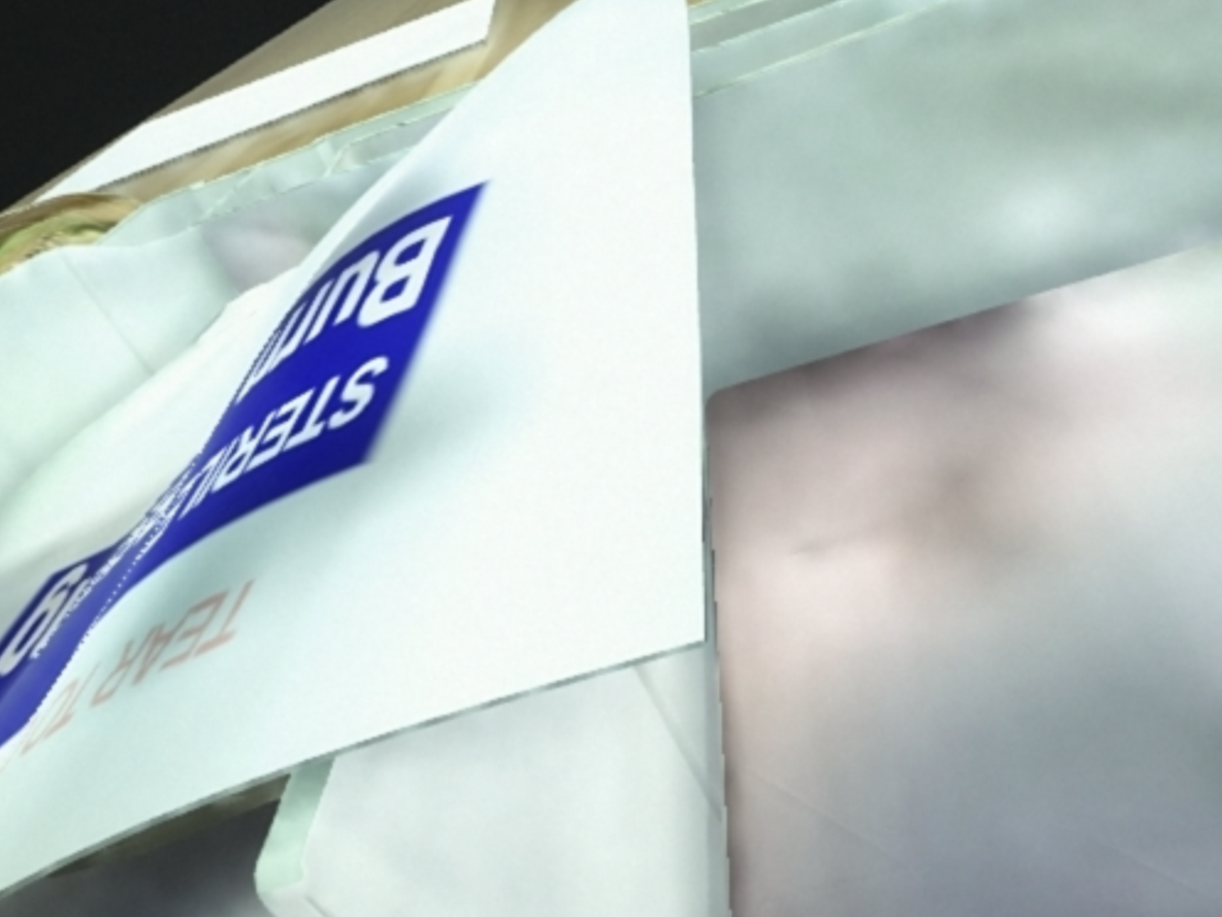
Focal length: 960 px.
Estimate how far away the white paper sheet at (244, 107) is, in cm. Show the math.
Real size ≈ 28.6 cm
Endpoints: (68, 175), (492, 13)
Size in the image = sqrt((492 - 68)^2 + (175 - 13)^2) = 454 px
Distance from the camera = focal length * real size / size in the image = 960 * 28.6 / 454 = 60.5 cm
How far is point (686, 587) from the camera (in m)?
0.03
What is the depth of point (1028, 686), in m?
0.07
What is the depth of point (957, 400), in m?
0.11
